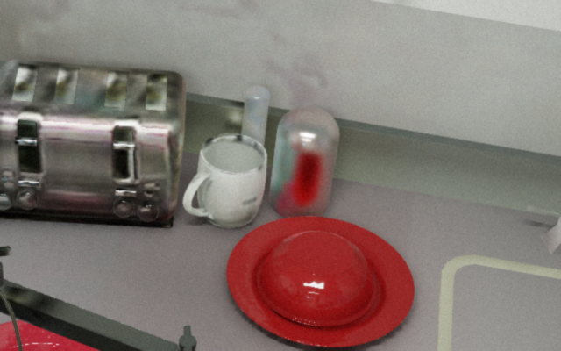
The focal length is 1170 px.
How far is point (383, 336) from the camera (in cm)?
156.7
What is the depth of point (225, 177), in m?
1.633
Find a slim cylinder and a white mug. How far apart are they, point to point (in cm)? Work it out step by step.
Slim cylinder: pixel (257, 92), depth ≈ 168.7 cm
White mug: pixel (232, 193), depth ≈ 164.8 cm
Difference in the image plane ≈ 14.8 cm
Depth difference = 168.7 − 164.8 = 3.9 cm
Straight-line distance = √(difference in the image plane² + depth difference²) = √(14.8² + 3.9²) = 15.3 cm
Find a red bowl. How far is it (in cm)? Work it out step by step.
Location: (304, 278)
Opposite edges: (255, 279), (374, 279)
Apparent size = 374 − 255 = 119 px
Actual size ≈ 16.2 cm
Distance from the camera = focal length × actual size ÷ apparent size = 1170 × 16.2 ÷ 119 = 159.3 cm
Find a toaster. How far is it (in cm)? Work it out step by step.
Location: (88, 134)
Opposite edges: (85, 223), (94, 64)
Apparent size = √((94 − 85)² + (223 − 64)²) = 159 px
Actual size ≈ 22.6 cm
Distance from the camera = focal length × actual size ÷ apparent size = 1170 × 22.6 ÷ 159 = 166.3 cm
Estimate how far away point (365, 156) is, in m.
1.796
